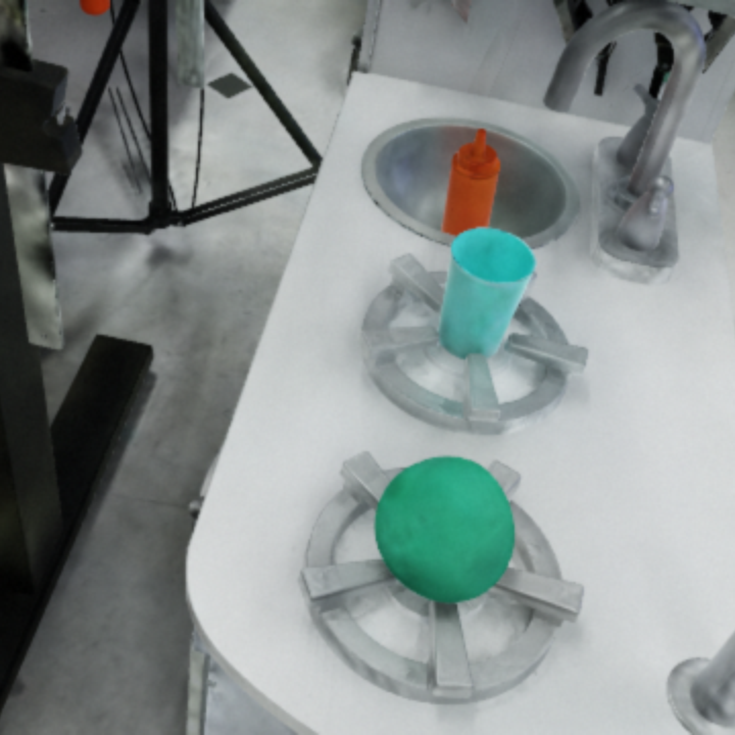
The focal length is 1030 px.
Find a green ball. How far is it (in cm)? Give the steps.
Pixel: (431, 544)
Edge pixels: (394, 476), (498, 581)
Size in the image = √((498 - 394)² + (581 - 476)²) = 148 px
True size ≈ 6.8 cm
Distance = focal length × true size / size in the image = 1030 × 6.8 / 148 = 47.3 cm
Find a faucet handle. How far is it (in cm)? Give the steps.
Pixel: (644, 223)
Edge pixels: (631, 248), (667, 176)
Size in the image = √((667 - 631)² + (248 - 176)²) = 80 px
True size ≈ 5.5 cm
Distance = focal length × true size / size in the image = 1030 × 5.5 / 80 = 70.8 cm
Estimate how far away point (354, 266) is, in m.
0.688
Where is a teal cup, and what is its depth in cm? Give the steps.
Pixel: (474, 321)
Edge pixels: (449, 352), (505, 231)
Size in the image = √((505 - 449)² + (352 - 231)²) = 133 px
True size ≈ 7.9 cm
Distance = focal length × true size / size in the image = 1030 × 7.9 / 133 = 61.2 cm
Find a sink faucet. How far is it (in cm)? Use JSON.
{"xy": [603, 31], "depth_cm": 64.2}
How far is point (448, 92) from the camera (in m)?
0.855
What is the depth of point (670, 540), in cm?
55.9
